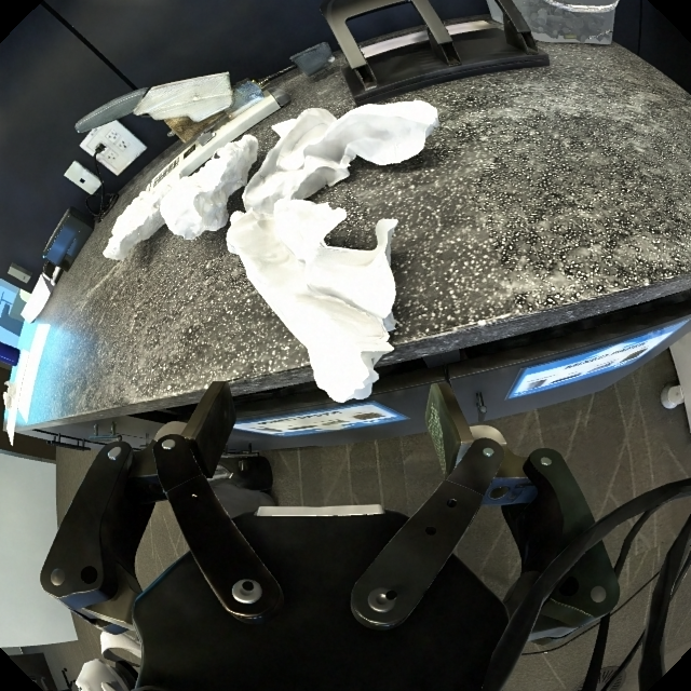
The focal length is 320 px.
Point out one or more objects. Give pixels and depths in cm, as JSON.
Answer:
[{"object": "crumpled white paper", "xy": [332, 323], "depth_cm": 16.4}, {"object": "white paper sheet", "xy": [31, 377], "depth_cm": 55.8}, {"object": "black desktop accessory", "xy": [520, 49], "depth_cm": 22.4}]

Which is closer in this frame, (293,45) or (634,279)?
(634,279)

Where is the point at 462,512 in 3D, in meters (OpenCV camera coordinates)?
(0.027, 0.039, 0.063)

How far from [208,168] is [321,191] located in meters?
0.14

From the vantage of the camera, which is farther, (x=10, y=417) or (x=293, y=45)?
(x=10, y=417)

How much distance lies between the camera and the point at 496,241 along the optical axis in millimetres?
191

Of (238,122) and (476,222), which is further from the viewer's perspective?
(238,122)

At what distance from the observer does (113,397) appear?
314 mm

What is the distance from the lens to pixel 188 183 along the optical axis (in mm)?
269

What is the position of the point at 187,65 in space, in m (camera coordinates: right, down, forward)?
(-0.321, -0.569, 0.403)

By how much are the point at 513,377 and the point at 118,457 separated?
0.42m

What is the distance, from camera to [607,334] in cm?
28.4

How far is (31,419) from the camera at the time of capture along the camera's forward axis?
485 mm

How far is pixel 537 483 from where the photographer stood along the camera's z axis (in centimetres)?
7.6

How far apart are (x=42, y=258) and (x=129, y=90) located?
0.81 m

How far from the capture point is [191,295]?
0.30m

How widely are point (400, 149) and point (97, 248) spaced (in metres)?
0.69

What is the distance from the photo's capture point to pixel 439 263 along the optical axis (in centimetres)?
20.2
